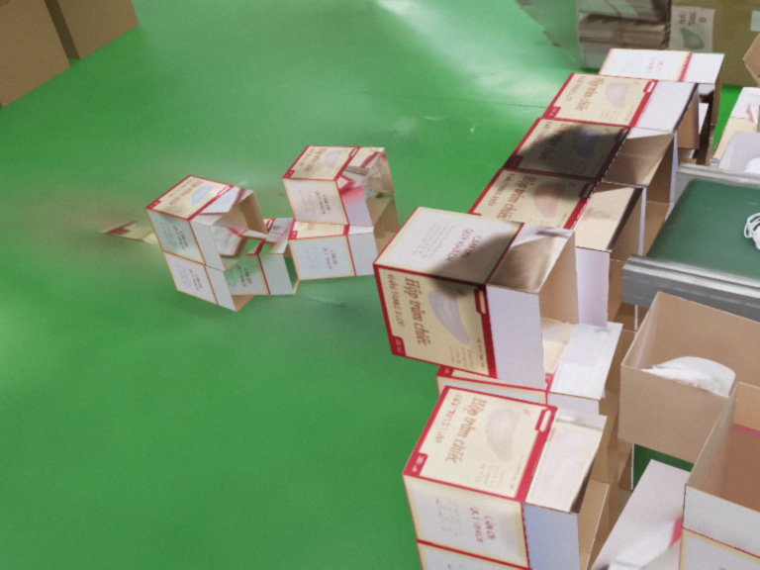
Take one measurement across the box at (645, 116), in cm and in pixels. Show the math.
Real span ≈ 32.7 cm
Edge pixels: (577, 73), (700, 150)
Span in pixels = sqrt((700 - 577)^2 + (150 - 73)^2) = 145 px
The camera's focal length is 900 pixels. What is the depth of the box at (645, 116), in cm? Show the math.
Distance from the camera = focal length * real span / span in pixels = 900 * 32.7 / 145 = 203.0 cm
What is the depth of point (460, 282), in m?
1.419
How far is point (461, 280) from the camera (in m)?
1.416
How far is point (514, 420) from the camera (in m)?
1.489
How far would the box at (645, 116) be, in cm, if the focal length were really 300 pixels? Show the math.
Distance from the camera = focal length * real span / span in pixels = 300 * 32.7 / 145 = 67.7 cm
